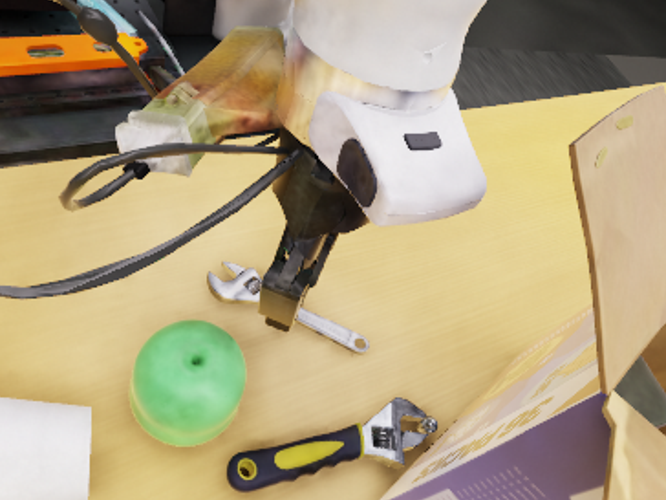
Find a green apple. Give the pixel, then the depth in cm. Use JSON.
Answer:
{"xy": [189, 383], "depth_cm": 30.4}

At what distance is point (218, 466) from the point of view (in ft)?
1.123

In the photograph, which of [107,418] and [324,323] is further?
[324,323]

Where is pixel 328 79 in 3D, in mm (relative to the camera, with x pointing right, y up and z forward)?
(-3, 77, 251)

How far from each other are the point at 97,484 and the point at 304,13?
30.2 centimetres

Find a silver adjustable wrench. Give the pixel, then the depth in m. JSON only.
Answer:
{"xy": [238, 293], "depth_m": 0.424}

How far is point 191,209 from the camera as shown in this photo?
1.560 feet

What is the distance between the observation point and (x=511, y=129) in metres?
0.741

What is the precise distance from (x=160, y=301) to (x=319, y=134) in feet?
0.721

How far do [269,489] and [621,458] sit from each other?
10.08 inches

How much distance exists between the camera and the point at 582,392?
0.660ft

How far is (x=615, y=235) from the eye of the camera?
18.1cm

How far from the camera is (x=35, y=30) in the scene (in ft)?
1.845

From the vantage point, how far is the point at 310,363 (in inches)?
16.39

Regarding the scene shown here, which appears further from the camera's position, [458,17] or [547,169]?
[547,169]

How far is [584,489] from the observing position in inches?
8.24

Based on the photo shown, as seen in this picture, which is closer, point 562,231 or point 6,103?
point 6,103

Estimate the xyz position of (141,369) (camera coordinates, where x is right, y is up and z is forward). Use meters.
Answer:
(-0.121, -0.076, 0.310)

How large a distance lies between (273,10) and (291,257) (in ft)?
1.418
